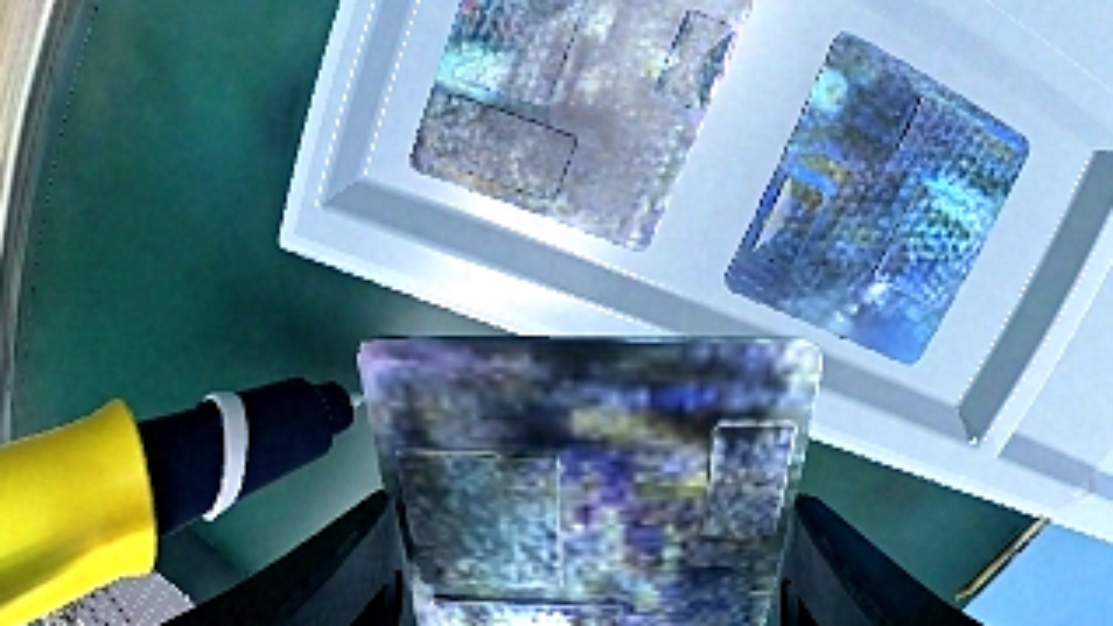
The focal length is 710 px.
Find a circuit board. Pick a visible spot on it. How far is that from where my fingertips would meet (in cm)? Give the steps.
Where the fingertips would meet: at (589, 534), depth ≈ 9.9 cm
Circuit board: at (565, 449), depth ≈ 9.1 cm
Forward = object depth − fingertip depth = 9.1 − 9.9 = -0.8 cm
Right of the fingertips ≈ -0.3 cm
Down from the fingertips ≈ -1.4 cm
Distance = √(forward² + right² + down²) = √((-0.8)² + (-0.3)² + (-1.4)²) = 1.6 cm
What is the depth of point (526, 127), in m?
0.147
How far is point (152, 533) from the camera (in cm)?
11.4
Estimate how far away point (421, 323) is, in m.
0.178
